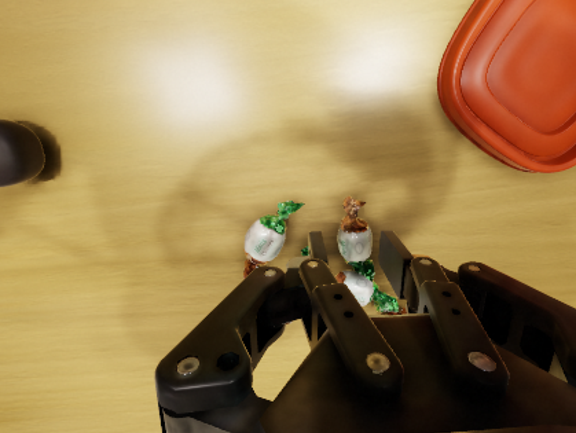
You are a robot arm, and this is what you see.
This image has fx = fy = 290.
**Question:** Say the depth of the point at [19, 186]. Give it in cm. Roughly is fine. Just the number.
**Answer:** 19

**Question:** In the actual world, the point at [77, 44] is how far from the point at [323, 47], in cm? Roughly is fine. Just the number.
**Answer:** 13

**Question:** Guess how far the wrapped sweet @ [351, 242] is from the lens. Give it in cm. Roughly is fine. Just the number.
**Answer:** 18

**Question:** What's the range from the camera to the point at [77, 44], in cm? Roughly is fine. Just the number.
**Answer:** 16

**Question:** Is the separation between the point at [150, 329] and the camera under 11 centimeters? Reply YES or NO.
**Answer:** NO.

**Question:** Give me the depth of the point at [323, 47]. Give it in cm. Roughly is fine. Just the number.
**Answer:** 15

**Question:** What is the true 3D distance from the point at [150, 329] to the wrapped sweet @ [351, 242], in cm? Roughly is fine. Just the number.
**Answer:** 15

